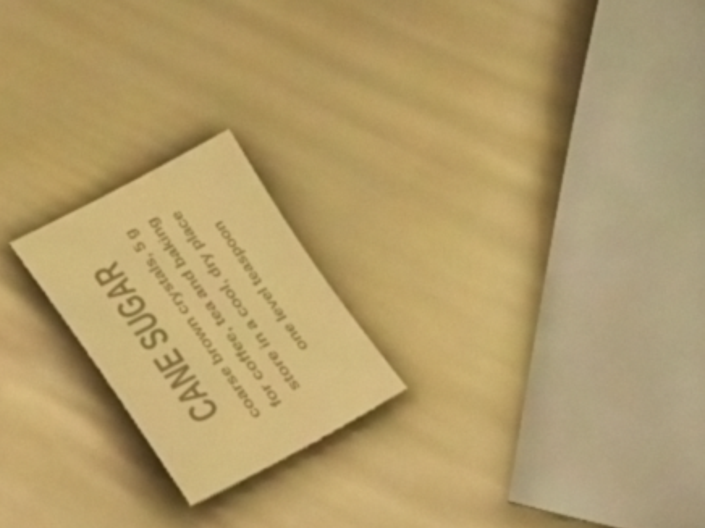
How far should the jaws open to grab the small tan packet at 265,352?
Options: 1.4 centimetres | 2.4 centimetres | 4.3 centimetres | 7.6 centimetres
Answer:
4.3 centimetres
